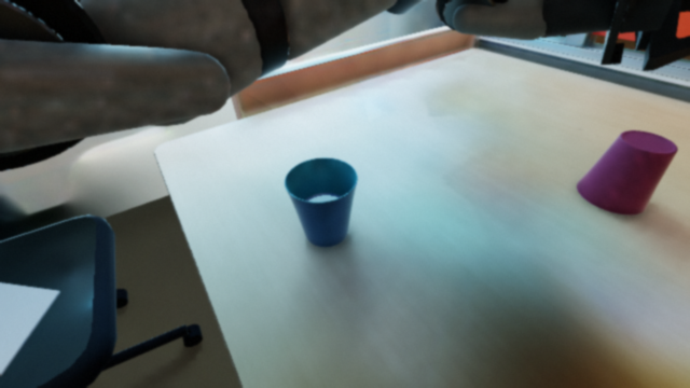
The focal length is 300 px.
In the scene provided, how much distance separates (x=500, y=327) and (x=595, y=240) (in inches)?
6.90

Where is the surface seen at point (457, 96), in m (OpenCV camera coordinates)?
(0.244, -0.212, 0.656)

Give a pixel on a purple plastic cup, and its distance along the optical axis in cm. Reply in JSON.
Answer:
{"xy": [619, 185], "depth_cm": 36.2}

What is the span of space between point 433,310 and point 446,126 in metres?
0.372

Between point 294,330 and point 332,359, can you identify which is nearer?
point 332,359

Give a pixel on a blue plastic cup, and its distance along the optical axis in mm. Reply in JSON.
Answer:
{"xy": [330, 212], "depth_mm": 304}

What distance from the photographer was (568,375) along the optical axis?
0.244 metres

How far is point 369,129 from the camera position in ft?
1.829

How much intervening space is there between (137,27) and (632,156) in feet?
1.542

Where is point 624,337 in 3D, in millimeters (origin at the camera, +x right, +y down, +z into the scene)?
(245, 126, 265)

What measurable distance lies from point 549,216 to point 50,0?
18.07 inches

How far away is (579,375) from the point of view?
24.4cm

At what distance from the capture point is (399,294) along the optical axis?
11.92 inches

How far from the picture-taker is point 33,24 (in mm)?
100

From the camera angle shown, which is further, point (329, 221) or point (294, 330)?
point (329, 221)

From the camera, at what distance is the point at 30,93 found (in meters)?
0.095

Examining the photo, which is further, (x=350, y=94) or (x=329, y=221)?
(x=350, y=94)

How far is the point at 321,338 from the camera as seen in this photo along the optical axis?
10.72 inches

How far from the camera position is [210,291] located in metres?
0.312
